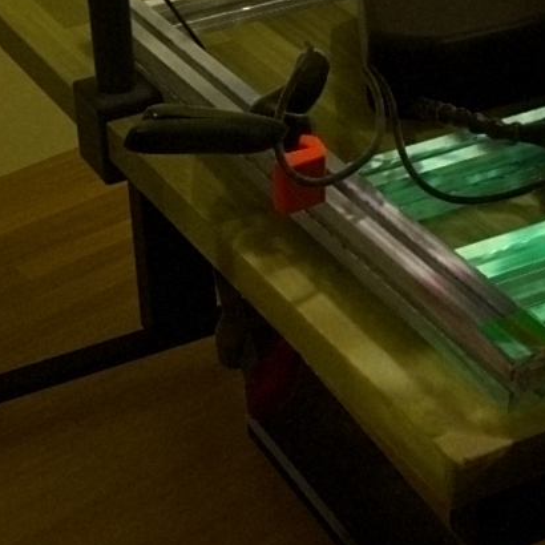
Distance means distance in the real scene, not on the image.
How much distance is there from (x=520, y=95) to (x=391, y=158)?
0.184 metres

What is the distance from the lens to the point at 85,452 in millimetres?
1941

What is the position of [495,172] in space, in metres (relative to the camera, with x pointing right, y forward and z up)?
(0.153, 1.009, 0.069)

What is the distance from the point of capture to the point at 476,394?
0.818 metres

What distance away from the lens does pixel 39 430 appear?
6.512 ft

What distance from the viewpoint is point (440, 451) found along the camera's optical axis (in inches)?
30.62

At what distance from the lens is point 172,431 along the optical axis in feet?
6.477

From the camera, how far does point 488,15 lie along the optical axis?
110.3cm

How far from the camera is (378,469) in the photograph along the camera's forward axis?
5.970 ft

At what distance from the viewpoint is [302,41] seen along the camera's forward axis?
1239 millimetres

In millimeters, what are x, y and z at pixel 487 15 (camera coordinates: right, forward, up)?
(161, 1103, 193)

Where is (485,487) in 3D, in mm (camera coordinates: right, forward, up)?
(116, 789, -117)

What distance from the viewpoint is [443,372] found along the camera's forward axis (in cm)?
83.6

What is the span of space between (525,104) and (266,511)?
2.800 ft
